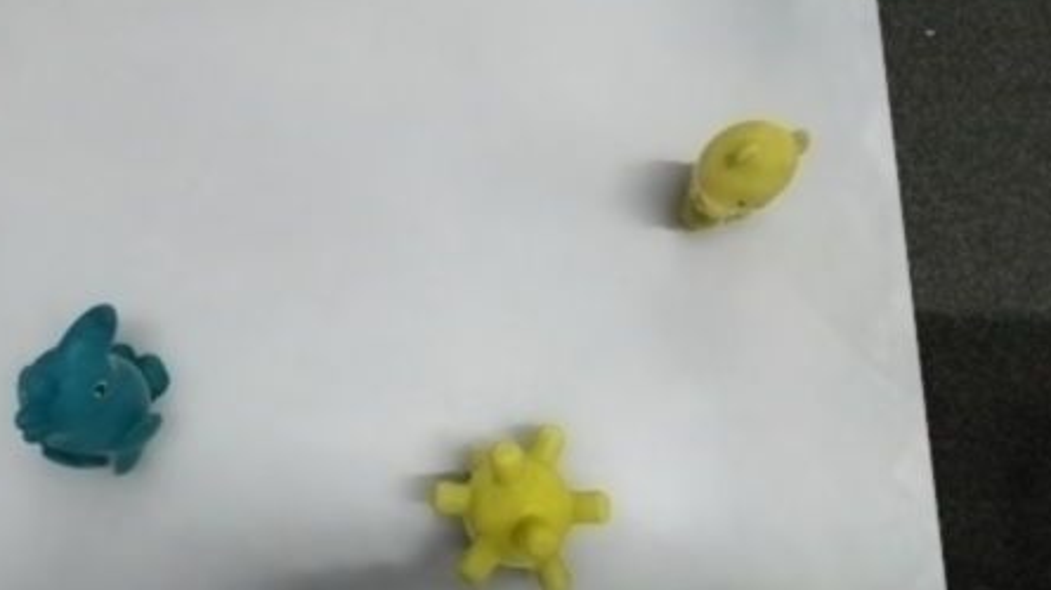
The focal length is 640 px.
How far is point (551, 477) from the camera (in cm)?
26.8
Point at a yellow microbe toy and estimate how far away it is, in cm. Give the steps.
Pixel: (508, 508)
Edges: (472, 539), (602, 491)
Size in pixels = sqrt((602 - 472)^2 + (539 - 491)^2) = 139 px
True size ≈ 5.8 cm
Depth = focal length * true size / size in pixels = 640 * 5.8 / 139 = 26.7 cm
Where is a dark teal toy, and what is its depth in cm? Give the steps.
Pixel: (88, 400)
Edges: (42, 453), (146, 354)
Size in pixels = sqrt((146 - 42)^2 + (453 - 354)^2) = 144 px
True size ≈ 5.9 cm
Depth = focal length * true size / size in pixels = 640 * 5.9 / 144 = 26.2 cm
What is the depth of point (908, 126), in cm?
113.6
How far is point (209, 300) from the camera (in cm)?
31.1
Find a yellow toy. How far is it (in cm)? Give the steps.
Pixel: (745, 154)
Edges: (699, 154), (776, 196)
Size in pixels = sqrt((776 - 699)^2 + (196 - 154)^2) = 88 px
True size ≈ 3.9 cm
Depth = focal length * true size / size in pixels = 640 * 3.9 / 88 = 28.4 cm
